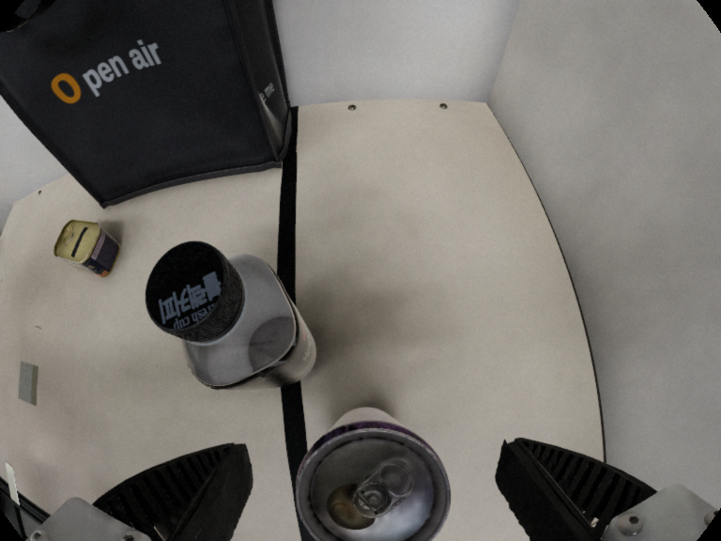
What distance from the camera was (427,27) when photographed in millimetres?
288

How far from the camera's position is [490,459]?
0.209 meters

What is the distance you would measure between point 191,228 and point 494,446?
0.389 metres

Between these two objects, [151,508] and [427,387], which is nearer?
[151,508]

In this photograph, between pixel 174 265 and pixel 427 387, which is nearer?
pixel 174 265

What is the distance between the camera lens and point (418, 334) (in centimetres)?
25.8

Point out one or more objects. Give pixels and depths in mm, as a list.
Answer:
- rectangular tin (87, 237): 251 mm
- black capped bottle (256, 344): 126 mm
- purple can (343, 490): 84 mm

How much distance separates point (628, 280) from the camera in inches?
7.63

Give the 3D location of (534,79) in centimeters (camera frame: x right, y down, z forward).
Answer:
(21.7, -23.8, 27.3)

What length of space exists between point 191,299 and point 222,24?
0.756 feet

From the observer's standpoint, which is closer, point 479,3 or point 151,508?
point 151,508

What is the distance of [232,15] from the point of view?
16.2 centimetres

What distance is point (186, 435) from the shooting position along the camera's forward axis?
8.50 inches

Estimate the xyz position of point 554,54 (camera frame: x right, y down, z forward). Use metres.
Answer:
(0.219, -0.244, 0.222)

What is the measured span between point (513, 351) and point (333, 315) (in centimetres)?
17.3

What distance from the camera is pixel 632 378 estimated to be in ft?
0.598

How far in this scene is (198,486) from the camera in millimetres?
67

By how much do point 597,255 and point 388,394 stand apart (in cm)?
24.8
